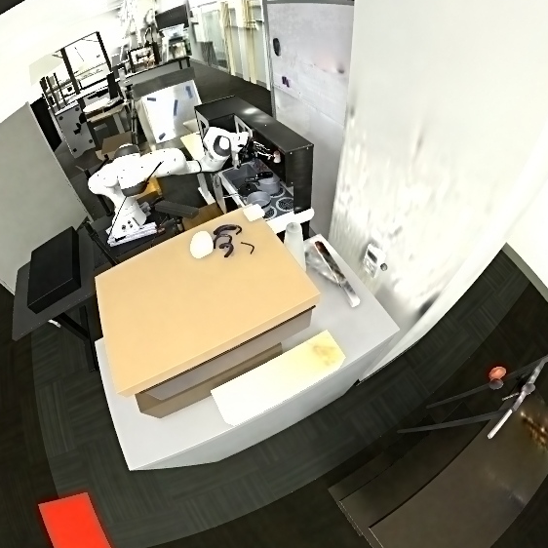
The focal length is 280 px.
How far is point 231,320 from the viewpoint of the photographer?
547mm

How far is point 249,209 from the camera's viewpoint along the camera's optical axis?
70.9 cm

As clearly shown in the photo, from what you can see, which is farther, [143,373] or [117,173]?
[117,173]

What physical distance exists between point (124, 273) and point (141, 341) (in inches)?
8.05

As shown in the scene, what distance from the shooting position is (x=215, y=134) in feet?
3.631

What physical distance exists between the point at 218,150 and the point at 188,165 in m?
0.146

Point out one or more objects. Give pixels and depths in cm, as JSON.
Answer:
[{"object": "pale yellow carton", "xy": [251, 393], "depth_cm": 61.8}, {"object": "large tan carton", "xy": [158, 299], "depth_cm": 58.4}]

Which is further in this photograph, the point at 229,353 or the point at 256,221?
the point at 256,221

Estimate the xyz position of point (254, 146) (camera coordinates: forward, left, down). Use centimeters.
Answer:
(125.1, 9.0, -61.0)

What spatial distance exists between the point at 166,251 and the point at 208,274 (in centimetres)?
14.5

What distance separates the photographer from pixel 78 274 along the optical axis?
4.255 feet

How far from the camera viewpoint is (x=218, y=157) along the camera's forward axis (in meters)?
1.108

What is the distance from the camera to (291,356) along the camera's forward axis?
66.7 cm

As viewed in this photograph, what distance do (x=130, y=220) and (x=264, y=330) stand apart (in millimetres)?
1165

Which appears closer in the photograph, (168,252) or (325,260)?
(168,252)

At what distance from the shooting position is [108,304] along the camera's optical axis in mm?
584

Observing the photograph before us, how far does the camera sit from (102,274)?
63.8 centimetres

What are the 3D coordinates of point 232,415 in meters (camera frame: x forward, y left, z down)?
(0.588, 0.096, 0.328)
